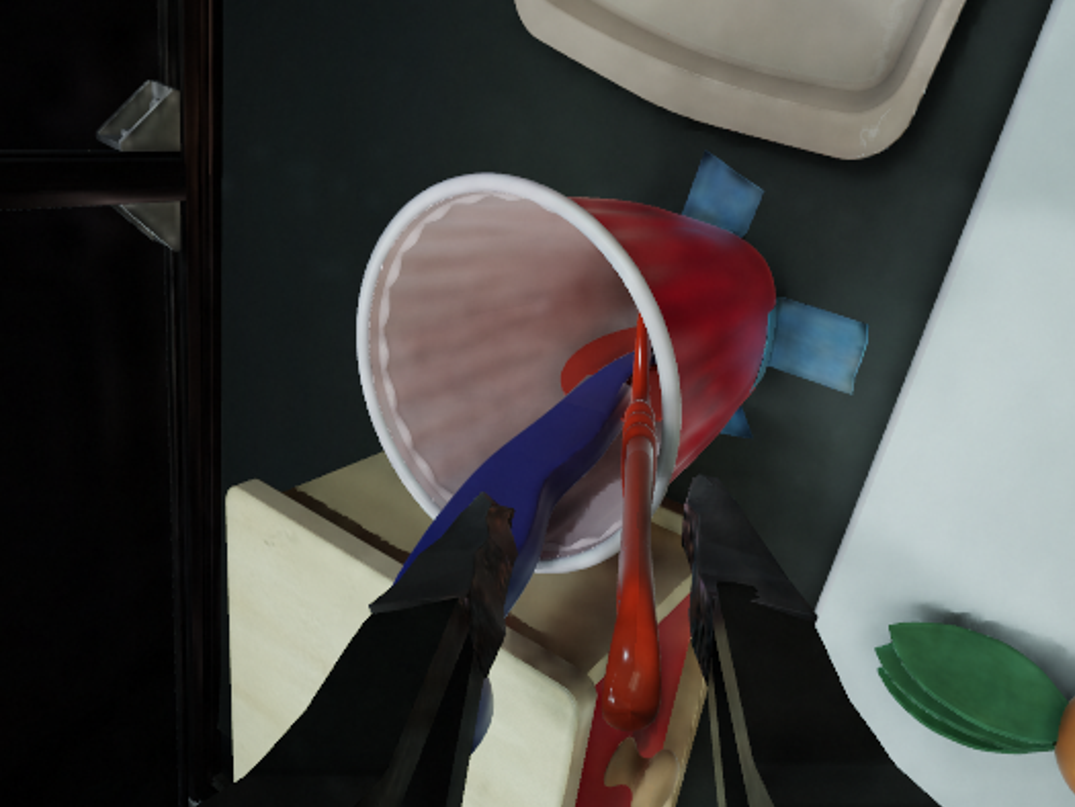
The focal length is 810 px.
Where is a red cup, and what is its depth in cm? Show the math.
Position in the image: (510, 324)
Opposite edges: (358, 366), (843, 317)
Size in pixels = √((843 - 358)² + (366 - 317)²) = 487 px
Actual size ≈ 15.1 cm
Distance from the camera = focal length × actual size / size in pixels = 810 × 15.1 / 487 = 25.1 cm
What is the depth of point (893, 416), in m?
0.257
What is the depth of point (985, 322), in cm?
23.5
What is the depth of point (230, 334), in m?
0.436
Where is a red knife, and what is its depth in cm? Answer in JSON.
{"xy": [639, 693], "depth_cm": 10.7}
